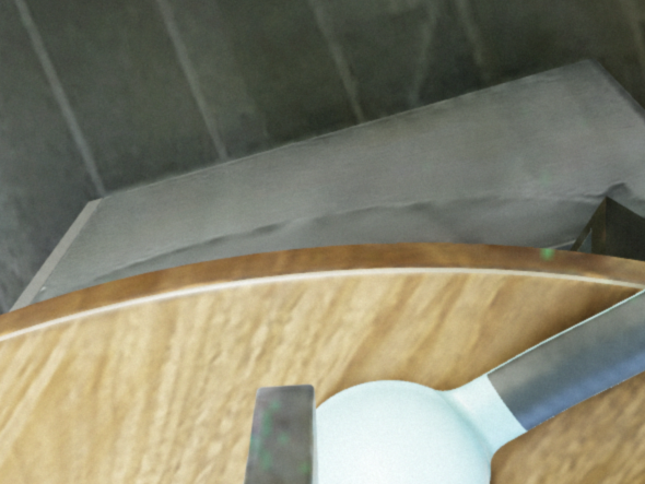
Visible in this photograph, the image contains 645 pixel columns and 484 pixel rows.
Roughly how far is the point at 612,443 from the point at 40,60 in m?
1.125

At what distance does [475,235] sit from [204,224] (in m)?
0.327

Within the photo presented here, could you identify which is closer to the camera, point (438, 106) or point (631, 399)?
point (631, 399)

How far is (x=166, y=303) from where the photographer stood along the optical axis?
391mm

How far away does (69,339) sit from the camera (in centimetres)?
39.6

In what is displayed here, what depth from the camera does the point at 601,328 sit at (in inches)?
14.85

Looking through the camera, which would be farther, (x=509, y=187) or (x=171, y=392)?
(x=509, y=187)

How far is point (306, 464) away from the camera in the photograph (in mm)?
139

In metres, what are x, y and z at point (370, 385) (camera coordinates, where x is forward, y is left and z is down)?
(0.395, -0.014, 0.043)

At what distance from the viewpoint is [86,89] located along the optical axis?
143.0 cm

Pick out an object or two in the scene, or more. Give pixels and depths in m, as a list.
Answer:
- blue utensil [380,441]: 0.374 m

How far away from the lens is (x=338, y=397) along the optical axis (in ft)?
1.301

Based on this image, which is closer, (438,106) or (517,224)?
(517,224)

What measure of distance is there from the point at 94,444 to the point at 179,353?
0.041m

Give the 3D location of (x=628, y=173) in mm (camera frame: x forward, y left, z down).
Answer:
(951, -224, -50)

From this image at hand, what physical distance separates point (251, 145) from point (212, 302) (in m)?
1.062

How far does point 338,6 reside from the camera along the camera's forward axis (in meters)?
1.393

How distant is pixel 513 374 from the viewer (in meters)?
0.389
